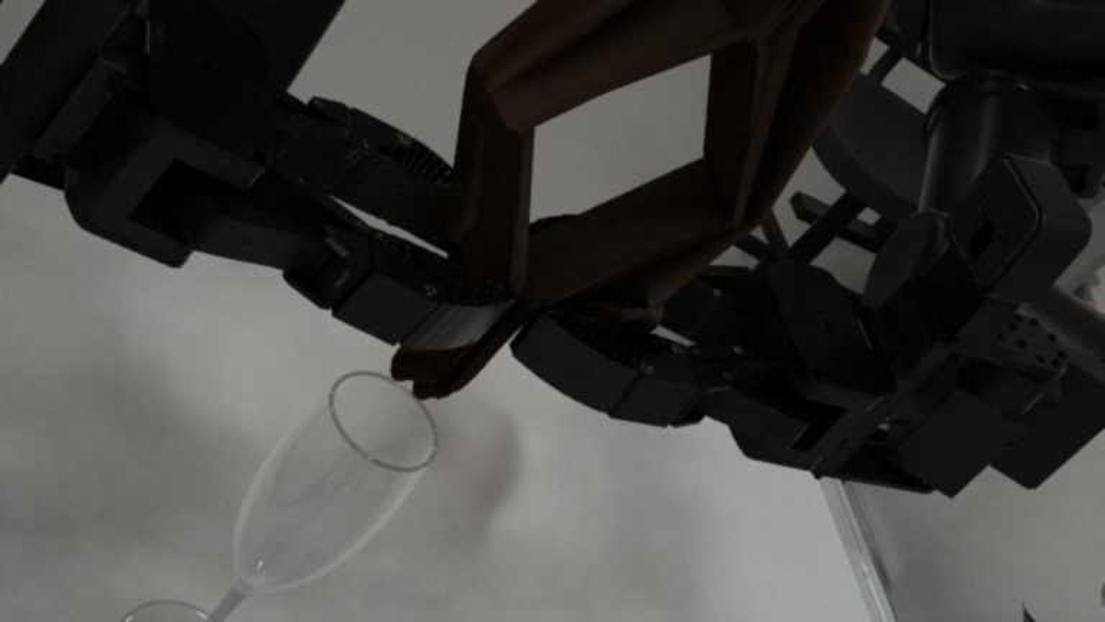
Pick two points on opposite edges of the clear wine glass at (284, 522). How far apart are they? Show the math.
Real size ~ 5.3 cm
Endpoints: (247, 490), (335, 567)
Apparent size = sqrt((335 - 247)**2 + (567 - 490)**2) = 117 px
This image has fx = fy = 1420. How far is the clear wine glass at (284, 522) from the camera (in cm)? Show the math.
Depth = focal length * real size / apparent size = 1420 * 5.3 / 117 = 64.3 cm
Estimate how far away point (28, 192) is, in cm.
89.7
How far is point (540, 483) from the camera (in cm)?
100.6
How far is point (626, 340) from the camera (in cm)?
56.8
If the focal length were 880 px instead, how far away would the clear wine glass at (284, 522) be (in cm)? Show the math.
Depth = focal length * real size / apparent size = 880 * 5.3 / 117 = 39.9 cm
